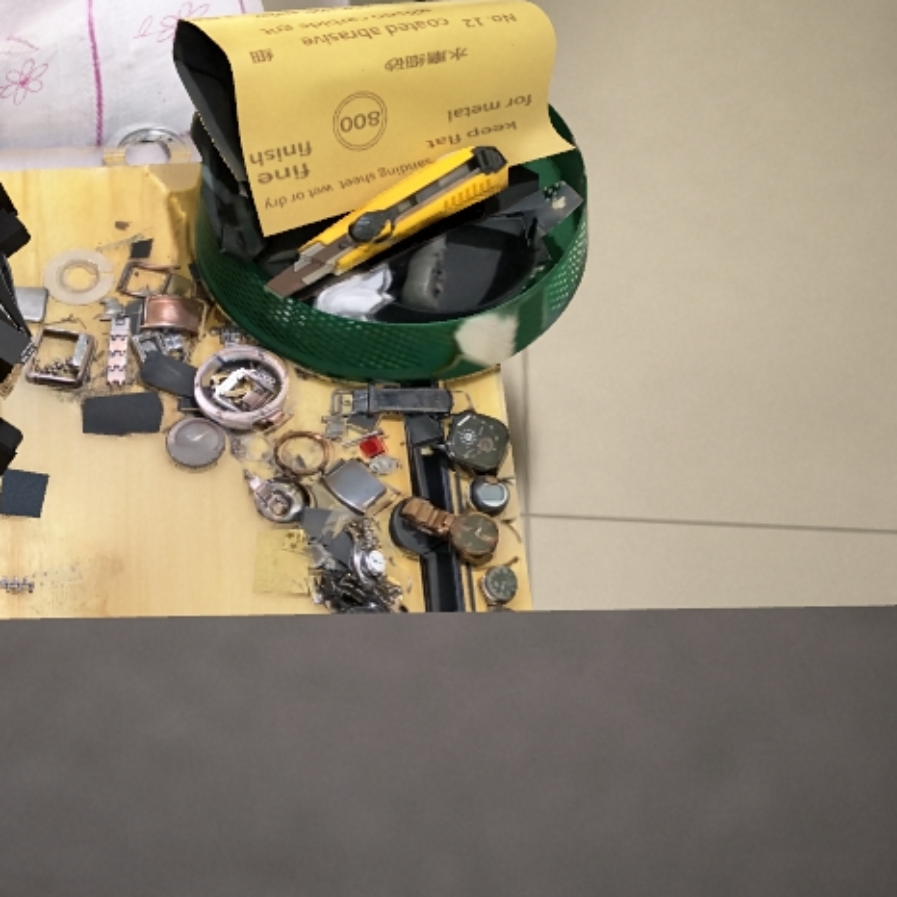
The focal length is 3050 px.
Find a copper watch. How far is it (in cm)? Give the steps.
Location: (468, 543)
Endpoints: (417, 498), (494, 548)
Apparent size = √((494 − 417)² + (548 − 498)²) = 92 px
Actual size ≈ 6.2 cm
Depth = focal length × actual size ÷ apparent size = 3050 × 6.2 ÷ 92 = 205.5 cm
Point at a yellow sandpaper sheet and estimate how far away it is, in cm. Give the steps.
Location: (278, 126)
Endpoints: (207, 132), (554, 33)
Apparent size = √((554 − 207)² + (132 − 33)²) = 361 px
Actual size ≈ 24.7 cm
Depth = focal length × actual size ÷ apparent size = 3050 × 24.7 ÷ 361 = 208.7 cm
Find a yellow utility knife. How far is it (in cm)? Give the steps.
Location: (397, 210)
Endpoints: (279, 273), (504, 156)
Apparent size = √((504 − 279)² + (273 − 156)²) = 254 px
Actual size ≈ 17.5 cm
Depth = focal length × actual size ÷ apparent size = 3050 × 17.5 ÷ 254 = 210.1 cm
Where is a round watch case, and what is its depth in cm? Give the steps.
Location: (276, 416)
Endpoints: (196, 376), (288, 394)
Apparent size = √((288 − 196)² + (394 − 376)²) = 94 px
Actual size ≈ 6.3 cm
Depth = focal length × actual size ÷ apparent size = 3050 × 6.3 ÷ 94 = 204.4 cm
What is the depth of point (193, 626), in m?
1.32
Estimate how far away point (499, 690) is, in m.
1.30
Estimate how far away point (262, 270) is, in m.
2.06
